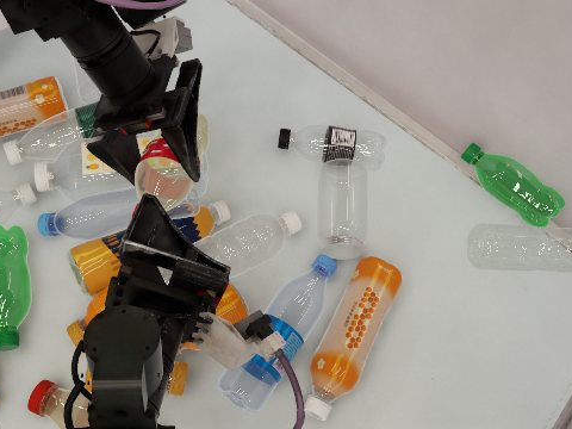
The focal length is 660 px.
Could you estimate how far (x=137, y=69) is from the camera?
62.5 centimetres

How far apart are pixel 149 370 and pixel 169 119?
0.812 feet

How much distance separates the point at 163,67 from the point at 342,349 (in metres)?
0.401

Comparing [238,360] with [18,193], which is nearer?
[238,360]

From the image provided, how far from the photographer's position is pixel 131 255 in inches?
22.97

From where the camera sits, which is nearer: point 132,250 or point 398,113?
point 132,250

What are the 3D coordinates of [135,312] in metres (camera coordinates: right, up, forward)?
(-0.115, -0.075, 0.498)

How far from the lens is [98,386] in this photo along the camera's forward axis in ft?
1.501

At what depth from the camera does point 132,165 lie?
0.696 meters

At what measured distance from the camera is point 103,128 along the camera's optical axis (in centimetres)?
63.8

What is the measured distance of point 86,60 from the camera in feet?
1.976

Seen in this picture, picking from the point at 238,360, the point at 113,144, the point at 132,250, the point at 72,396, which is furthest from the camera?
the point at 113,144

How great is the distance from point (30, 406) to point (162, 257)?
12.89 inches

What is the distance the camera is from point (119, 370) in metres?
0.466

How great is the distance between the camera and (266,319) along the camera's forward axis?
610mm

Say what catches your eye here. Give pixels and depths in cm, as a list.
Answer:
- green plastic bottle (518, 188): 96.1 cm

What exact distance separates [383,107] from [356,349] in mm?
436

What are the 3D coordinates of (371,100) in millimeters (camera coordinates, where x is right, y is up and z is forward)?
(139, 186, 1081)
